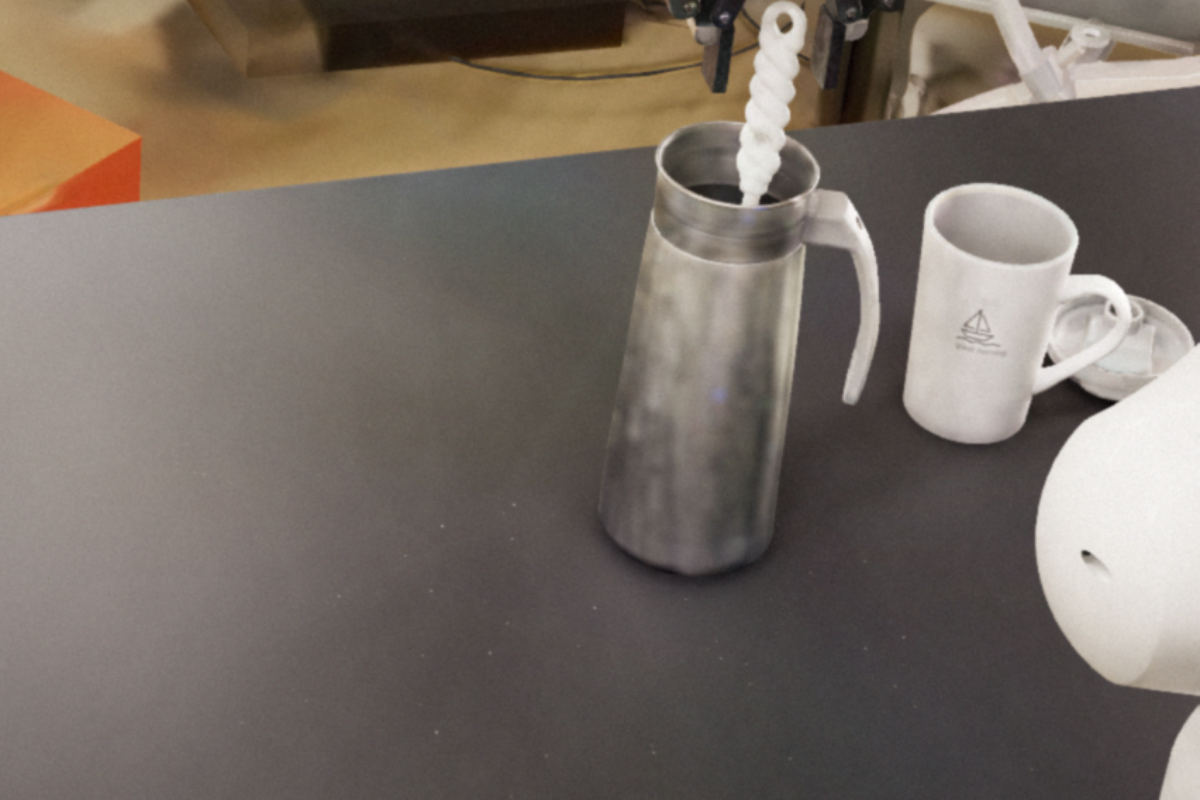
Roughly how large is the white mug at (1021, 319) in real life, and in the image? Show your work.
Actual size ≈ 14.0 cm
Edge pixels: (1007, 439), (1036, 194)
Size in pixels = √((1036 - 1007)² + (439 - 194)²) = 247 px
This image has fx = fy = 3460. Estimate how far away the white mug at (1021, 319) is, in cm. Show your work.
Distance = focal length × actual size / size in pixels = 3460 × 14.0 / 247 = 196.1 cm
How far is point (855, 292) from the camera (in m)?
2.083
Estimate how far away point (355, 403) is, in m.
1.943
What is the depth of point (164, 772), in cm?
167.4
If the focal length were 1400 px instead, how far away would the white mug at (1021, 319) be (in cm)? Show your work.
Distance = focal length × actual size / size in pixels = 1400 × 14.0 / 247 = 79.4 cm
